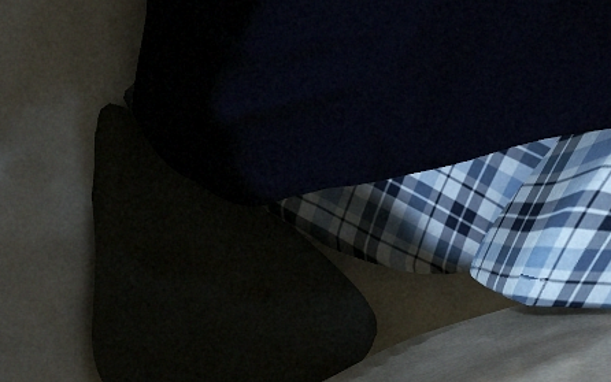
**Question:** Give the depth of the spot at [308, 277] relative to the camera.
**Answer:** 49.0 cm.

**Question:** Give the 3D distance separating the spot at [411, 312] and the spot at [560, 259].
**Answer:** 20.3 cm.

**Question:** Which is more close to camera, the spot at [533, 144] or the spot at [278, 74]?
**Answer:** The spot at [278, 74].

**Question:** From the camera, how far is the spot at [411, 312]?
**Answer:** 58.1 cm.

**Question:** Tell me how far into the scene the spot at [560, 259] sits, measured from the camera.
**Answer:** 38.7 cm.

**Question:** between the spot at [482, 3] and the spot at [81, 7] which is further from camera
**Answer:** The spot at [81, 7].

